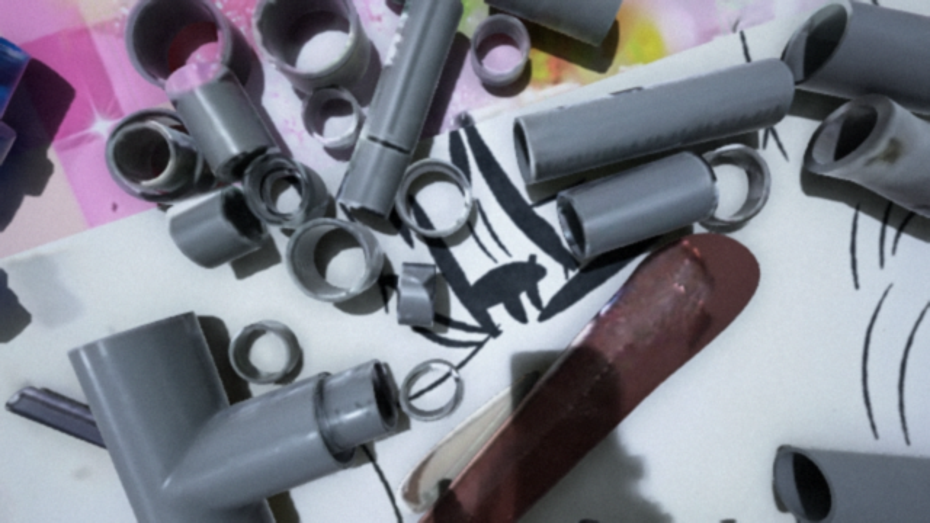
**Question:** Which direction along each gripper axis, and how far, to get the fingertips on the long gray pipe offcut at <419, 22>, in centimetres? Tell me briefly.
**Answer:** About 1.6 cm to the left, 12.7 cm up and 7.8 cm forward.

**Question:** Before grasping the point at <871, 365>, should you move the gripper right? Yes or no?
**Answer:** yes

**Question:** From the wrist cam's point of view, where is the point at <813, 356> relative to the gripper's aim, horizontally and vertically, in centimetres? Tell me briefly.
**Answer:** Needs 14.1 cm to the right and 0.6 cm up to point at the point at <813, 356>.

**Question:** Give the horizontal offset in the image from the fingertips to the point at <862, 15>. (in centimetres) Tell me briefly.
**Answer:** It comes to 12.6 cm to the right.

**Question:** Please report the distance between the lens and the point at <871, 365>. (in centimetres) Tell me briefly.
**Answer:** About 15.7 cm.

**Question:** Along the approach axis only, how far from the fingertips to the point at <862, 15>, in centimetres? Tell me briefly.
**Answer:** Approx. 7.1 cm.

